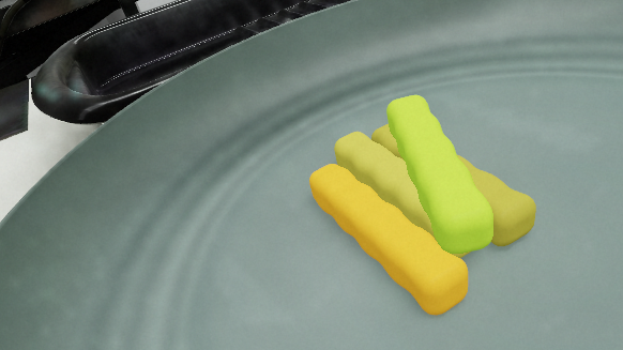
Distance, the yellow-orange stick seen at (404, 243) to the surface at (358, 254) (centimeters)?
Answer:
around 1.9 cm
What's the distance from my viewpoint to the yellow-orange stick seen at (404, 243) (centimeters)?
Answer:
around 9.5 cm
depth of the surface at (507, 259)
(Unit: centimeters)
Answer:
around 10.1 cm
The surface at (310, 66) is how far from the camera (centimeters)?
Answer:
around 18.3 cm
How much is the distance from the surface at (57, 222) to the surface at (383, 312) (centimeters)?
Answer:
around 8.7 cm
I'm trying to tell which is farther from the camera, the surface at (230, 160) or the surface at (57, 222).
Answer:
the surface at (230, 160)
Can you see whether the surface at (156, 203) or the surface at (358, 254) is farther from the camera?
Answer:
the surface at (156, 203)
